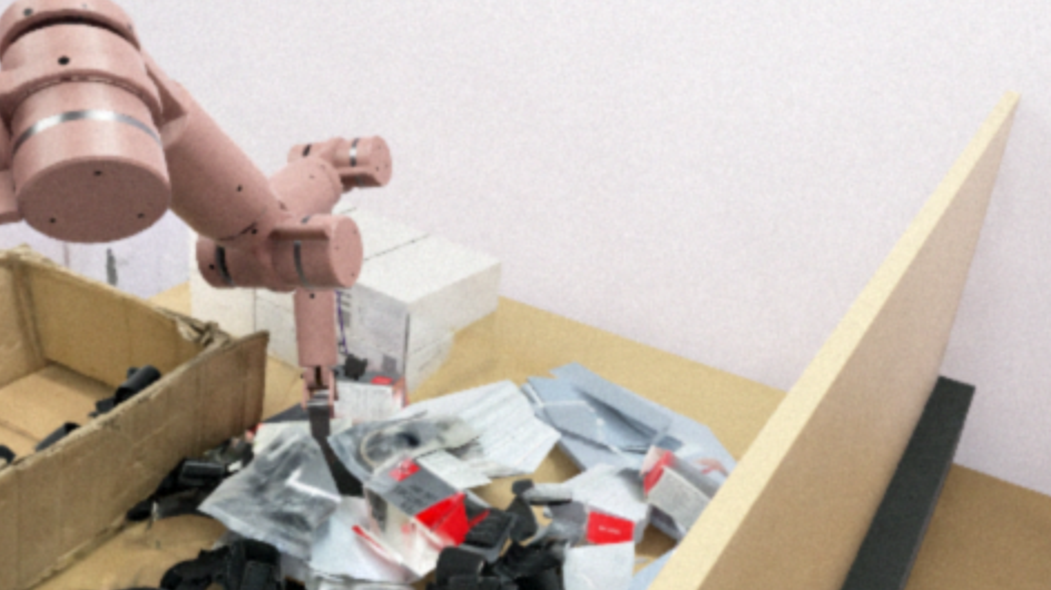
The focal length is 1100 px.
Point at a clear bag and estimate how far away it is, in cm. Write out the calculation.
Position in the image: (375, 437)
Endpoints: (338, 458), (471, 426)
Apparent size = sqrt((471 - 338)**2 + (458 - 426)**2) = 137 px
Physical size ~ 14.1 cm
Distance from the camera = focal length * physical size / apparent size = 1100 * 14.1 / 137 = 113.2 cm
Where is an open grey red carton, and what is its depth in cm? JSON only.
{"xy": [426, 528], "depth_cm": 102.6}
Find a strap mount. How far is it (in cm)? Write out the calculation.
Position in the image: (517, 522)
Endpoints: (438, 555), (558, 557)
Apparent size = sqrt((558 - 438)**2 + (557 - 555)**2) = 120 px
Physical size ~ 11.4 cm
Distance from the camera = focal length * physical size / apparent size = 1100 * 11.4 / 120 = 104.5 cm
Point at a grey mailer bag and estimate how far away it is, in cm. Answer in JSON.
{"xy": [584, 413], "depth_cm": 140.8}
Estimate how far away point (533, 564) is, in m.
1.058
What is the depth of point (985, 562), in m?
1.334
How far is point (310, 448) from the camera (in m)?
1.110
